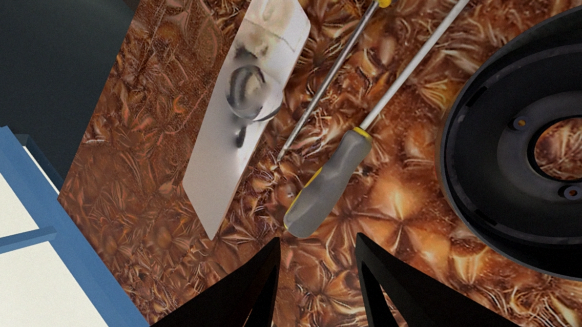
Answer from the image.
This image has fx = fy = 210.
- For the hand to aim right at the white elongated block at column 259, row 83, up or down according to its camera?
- Up.
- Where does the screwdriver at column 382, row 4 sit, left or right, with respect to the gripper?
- Right.
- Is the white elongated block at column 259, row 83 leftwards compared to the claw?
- Yep.
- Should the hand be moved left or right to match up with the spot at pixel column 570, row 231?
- Right.
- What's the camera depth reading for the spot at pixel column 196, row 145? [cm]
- 19.7 centimeters.
